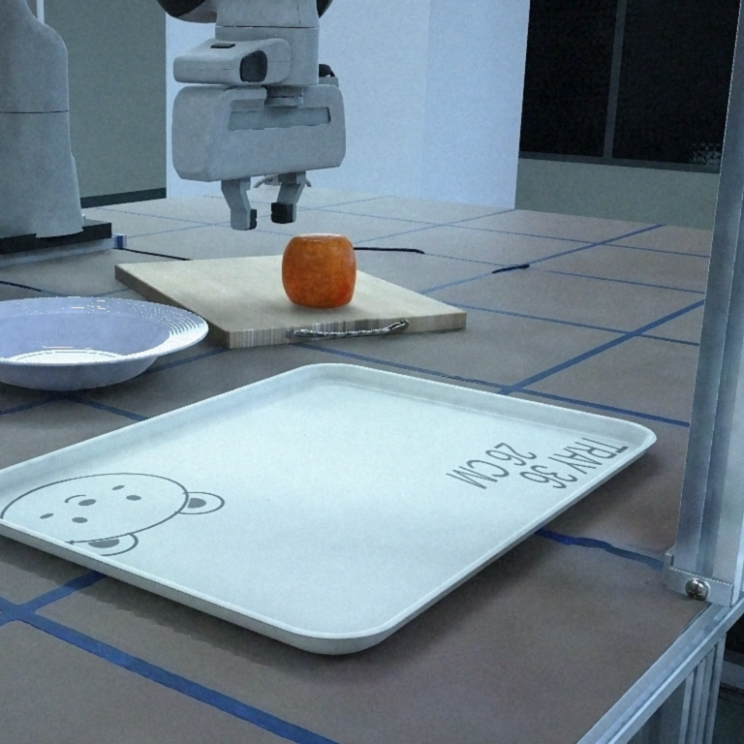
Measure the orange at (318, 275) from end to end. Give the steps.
Actual size ~ 6.8 cm
Endpoints: (318, 233), (318, 309)
Size in pixels = 309 - 233 = 76 px
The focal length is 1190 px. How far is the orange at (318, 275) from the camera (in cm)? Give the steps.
Depth = focal length * actual size / size in pixels = 1190 * 6.8 / 76 = 106.5 cm
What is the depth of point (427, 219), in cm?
179.4
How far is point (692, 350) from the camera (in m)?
1.042
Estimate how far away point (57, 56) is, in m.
1.354
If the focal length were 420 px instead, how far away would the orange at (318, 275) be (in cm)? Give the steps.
Depth = focal length * actual size / size in pixels = 420 * 6.8 / 76 = 37.6 cm
